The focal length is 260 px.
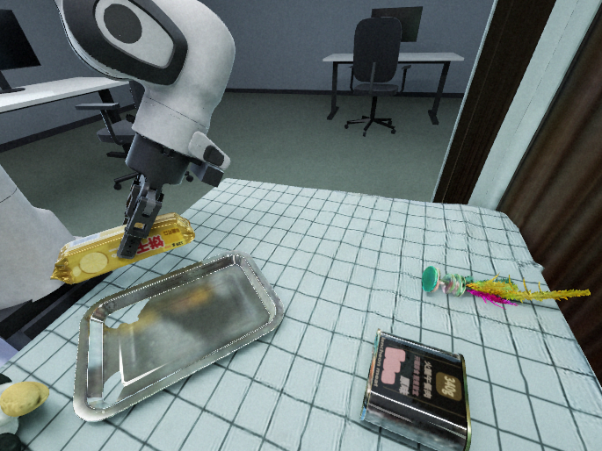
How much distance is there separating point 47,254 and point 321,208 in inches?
18.90

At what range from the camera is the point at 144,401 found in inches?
11.49

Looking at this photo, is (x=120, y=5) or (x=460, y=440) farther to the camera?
(x=120, y=5)

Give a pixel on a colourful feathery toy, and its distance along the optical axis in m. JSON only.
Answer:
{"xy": [485, 289], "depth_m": 0.376}

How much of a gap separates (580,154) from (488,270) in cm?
21.7

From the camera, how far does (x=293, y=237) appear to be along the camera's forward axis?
20.43 inches

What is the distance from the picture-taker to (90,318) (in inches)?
14.27

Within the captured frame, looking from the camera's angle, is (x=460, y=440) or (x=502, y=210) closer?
(x=460, y=440)

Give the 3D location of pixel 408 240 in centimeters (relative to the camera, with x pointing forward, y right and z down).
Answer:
(49.9, 20.3, 3.0)

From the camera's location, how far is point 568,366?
30.8 centimetres

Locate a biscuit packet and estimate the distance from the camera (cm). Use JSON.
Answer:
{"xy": [81, 251], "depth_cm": 35.6}

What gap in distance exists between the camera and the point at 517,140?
503 mm

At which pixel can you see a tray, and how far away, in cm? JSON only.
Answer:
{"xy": [247, 317], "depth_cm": 37.3}

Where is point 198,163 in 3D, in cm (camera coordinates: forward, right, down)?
(40.5, -15.7, -9.4)

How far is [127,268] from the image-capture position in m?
0.46

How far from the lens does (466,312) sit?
37.1cm

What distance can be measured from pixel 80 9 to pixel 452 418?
512 millimetres

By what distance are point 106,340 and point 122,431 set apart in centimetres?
12.5

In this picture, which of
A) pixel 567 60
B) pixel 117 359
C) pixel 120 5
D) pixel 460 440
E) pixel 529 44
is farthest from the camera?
pixel 529 44

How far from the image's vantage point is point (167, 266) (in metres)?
0.46
